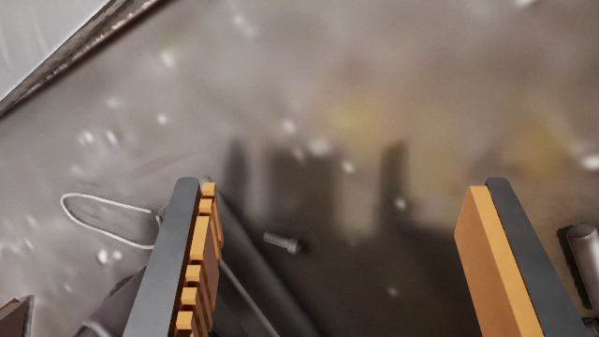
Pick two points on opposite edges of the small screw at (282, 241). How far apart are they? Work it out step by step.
Physical span ≈ 1.7 cm
Edge pixels: (263, 235), (302, 248)
Span in the image = sqrt((302 - 263)^2 + (248 - 235)^2) = 41 px
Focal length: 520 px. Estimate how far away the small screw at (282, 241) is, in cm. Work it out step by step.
Distance from the camera = focal length * physical span / span in the image = 520 * 1.7 / 41 = 21.6 cm
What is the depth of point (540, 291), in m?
0.076
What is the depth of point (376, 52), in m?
0.161
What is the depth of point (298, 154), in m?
0.190
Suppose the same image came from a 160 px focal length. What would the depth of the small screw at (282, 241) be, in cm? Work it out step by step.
Distance from the camera = focal length * physical span / span in the image = 160 * 1.7 / 41 = 6.6 cm
